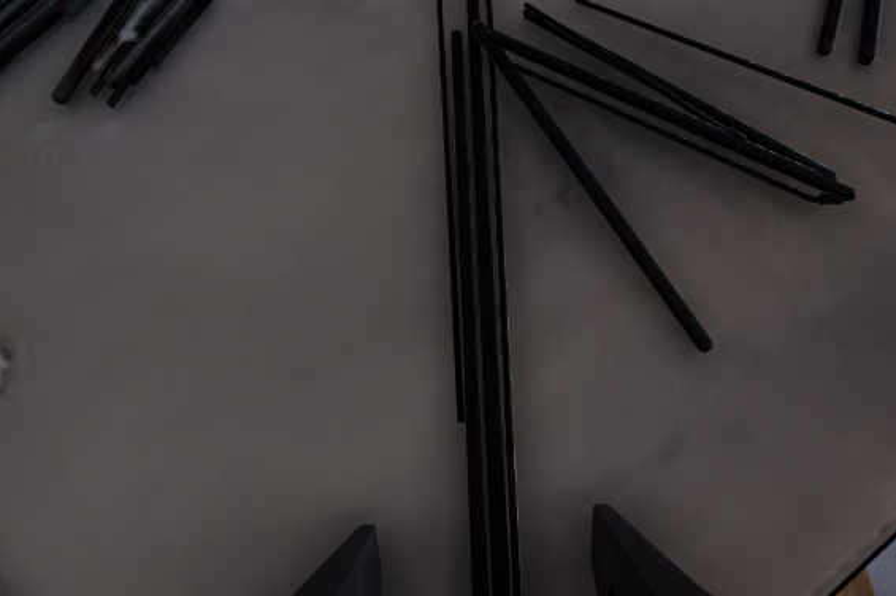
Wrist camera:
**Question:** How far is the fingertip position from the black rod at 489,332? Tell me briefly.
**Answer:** Estimated at 44 millimeters.

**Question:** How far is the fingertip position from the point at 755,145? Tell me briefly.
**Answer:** Estimated at 107 millimeters.

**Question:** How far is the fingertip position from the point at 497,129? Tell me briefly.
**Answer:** Estimated at 99 millimeters.

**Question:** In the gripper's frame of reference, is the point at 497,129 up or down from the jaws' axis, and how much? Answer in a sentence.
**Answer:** The TCP, moving up or down in the tool frame to center on the point at 497,129, needs to go 73 millimeters up.

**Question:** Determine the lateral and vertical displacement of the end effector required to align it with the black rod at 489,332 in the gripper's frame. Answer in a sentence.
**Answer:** Move 1 millimeter to the right and 32 millimeters up.

